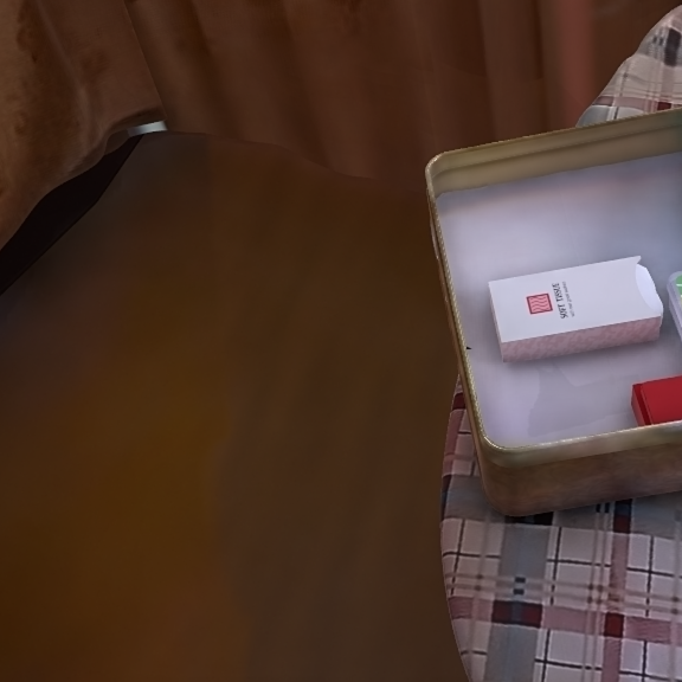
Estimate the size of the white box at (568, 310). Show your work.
Actual size: about 8.3 cm
Edges: (495, 323), (658, 295)
Size in the image = sqrt((658 - 495)^2 + (323 - 295)^2) = 165 px
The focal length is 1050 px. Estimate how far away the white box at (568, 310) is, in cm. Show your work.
Distance = focal length * actual size / size in the image = 1050 * 8.3 / 165 = 52.8 cm
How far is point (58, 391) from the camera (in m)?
1.343
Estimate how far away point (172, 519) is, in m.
1.191
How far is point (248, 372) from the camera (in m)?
1.303
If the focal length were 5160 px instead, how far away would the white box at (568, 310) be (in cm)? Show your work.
Distance = focal length * actual size / size in the image = 5160 * 8.3 / 165 = 259.6 cm
